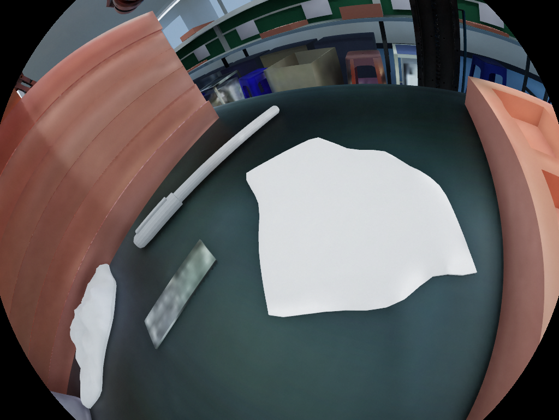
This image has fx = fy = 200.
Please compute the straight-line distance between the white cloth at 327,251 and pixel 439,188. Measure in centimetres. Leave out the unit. 7.1
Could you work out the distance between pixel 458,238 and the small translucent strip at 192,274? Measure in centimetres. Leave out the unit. 14.2
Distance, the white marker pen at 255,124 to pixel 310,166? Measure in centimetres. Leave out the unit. 8.4
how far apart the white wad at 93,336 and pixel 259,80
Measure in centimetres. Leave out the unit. 202.4
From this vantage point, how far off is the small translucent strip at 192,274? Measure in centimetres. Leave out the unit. 10.8
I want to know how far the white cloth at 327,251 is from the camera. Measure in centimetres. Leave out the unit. 8.6
